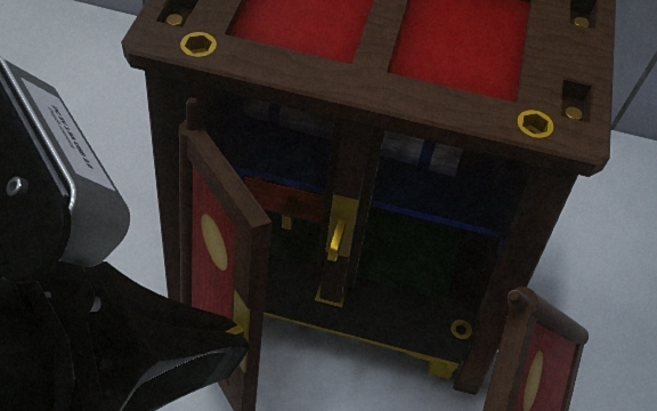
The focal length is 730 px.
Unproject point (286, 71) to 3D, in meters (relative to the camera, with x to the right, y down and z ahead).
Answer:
(-0.016, -0.052, 0.286)

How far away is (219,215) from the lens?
303mm

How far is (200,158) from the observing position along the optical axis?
0.295m

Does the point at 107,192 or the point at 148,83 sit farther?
the point at 148,83

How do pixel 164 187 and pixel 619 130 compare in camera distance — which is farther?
pixel 619 130

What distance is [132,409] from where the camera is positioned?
11.01 inches

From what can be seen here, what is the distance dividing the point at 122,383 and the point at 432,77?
167 millimetres

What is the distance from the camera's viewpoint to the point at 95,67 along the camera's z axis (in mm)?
598

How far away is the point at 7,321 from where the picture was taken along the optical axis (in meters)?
0.227

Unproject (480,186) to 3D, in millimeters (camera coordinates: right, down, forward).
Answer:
(80, -10, 383)

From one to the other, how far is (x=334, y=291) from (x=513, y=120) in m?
0.163

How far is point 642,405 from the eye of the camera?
46.3cm

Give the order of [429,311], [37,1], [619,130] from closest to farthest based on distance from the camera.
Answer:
[429,311]
[619,130]
[37,1]

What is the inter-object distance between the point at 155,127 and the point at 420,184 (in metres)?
0.138

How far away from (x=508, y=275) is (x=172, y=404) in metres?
0.221

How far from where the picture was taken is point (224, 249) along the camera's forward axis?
1.022ft

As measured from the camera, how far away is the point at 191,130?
303 mm
